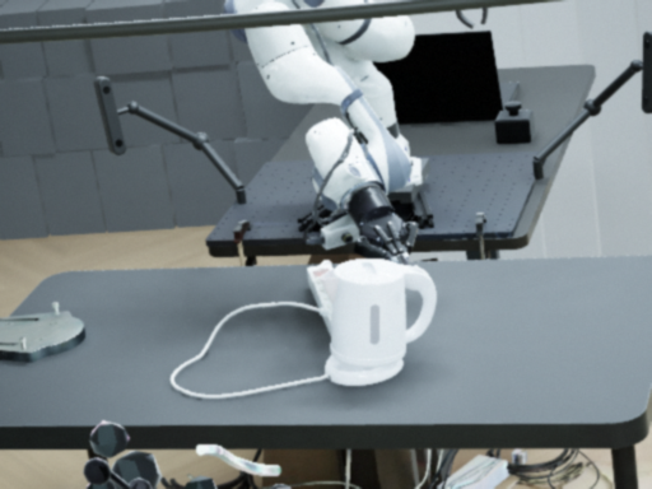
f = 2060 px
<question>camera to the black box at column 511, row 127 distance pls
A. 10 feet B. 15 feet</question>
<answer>B</answer>
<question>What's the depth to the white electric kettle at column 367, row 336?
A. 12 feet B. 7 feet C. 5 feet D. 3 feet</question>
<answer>A</answer>
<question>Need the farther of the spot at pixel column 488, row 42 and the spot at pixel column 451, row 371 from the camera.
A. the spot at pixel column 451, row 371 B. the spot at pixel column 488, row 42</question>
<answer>B</answer>
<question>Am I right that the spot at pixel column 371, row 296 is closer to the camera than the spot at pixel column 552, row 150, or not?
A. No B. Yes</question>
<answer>B</answer>
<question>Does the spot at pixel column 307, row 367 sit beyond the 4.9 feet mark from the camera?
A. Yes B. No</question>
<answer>A</answer>
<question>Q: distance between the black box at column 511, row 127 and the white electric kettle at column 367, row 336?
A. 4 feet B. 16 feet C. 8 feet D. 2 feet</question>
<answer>A</answer>
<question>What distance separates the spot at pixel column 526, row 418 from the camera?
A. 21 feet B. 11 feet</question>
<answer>B</answer>
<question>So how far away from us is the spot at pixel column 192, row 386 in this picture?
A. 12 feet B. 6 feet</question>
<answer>A</answer>
